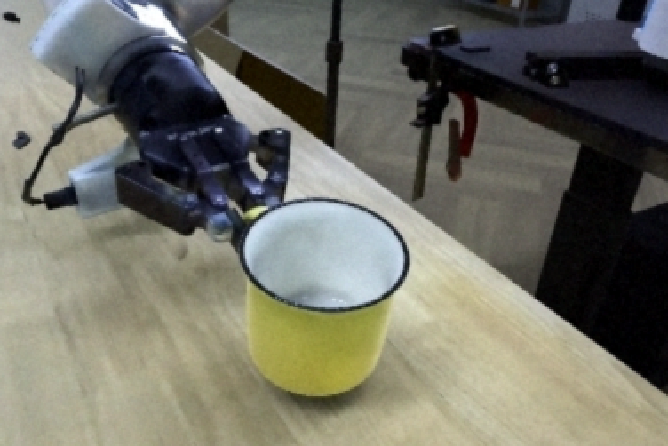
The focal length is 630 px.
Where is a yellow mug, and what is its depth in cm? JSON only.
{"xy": [292, 260], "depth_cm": 40.5}
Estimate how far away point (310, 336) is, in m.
0.337
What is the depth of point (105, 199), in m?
0.514
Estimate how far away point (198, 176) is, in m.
0.411
